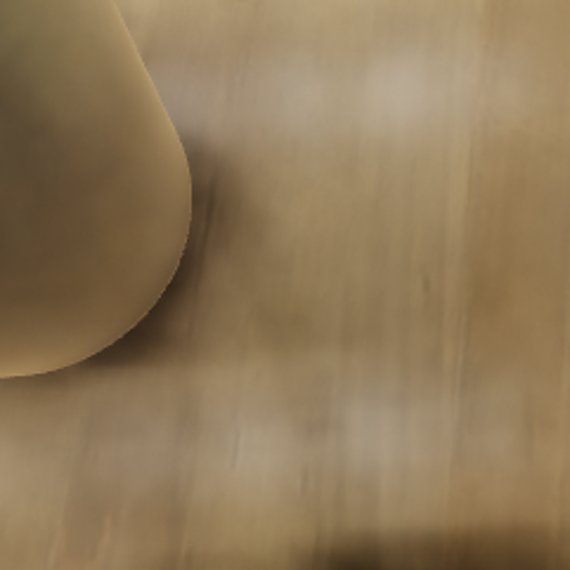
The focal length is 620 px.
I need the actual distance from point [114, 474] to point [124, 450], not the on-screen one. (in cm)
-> 0.5cm
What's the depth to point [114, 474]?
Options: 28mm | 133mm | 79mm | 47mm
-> 133mm
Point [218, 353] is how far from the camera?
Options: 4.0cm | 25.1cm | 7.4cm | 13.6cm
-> 13.6cm
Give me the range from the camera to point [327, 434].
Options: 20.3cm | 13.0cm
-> 13.0cm
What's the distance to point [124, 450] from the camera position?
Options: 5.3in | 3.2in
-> 5.3in
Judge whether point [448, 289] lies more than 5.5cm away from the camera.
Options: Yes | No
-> Yes
